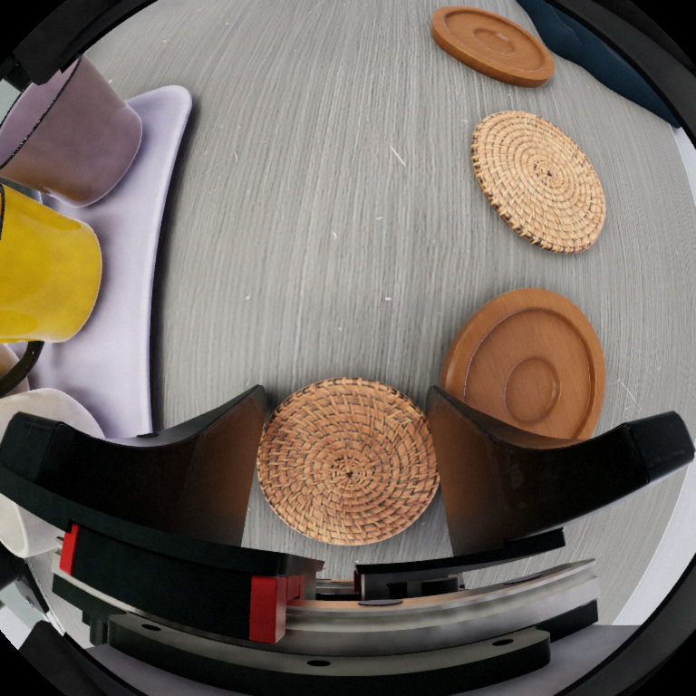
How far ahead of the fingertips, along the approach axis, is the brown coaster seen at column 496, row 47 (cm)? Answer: 19.7 centimeters
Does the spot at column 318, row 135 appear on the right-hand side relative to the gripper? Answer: no
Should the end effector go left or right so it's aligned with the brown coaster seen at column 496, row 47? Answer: right
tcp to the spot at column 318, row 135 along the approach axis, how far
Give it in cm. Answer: 11.1 centimeters
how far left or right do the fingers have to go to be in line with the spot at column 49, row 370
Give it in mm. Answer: left 218 millimeters
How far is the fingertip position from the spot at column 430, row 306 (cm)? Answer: 5.8 centimeters
